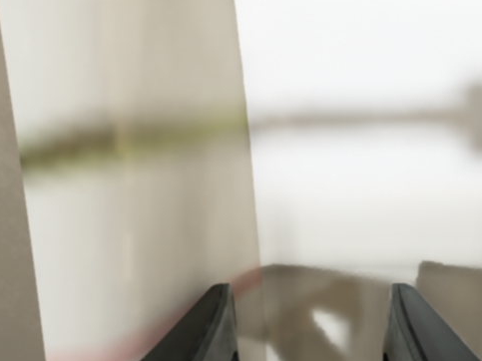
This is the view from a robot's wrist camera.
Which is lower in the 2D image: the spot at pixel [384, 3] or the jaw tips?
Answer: The jaw tips
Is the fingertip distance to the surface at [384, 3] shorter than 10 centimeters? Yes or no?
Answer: Yes
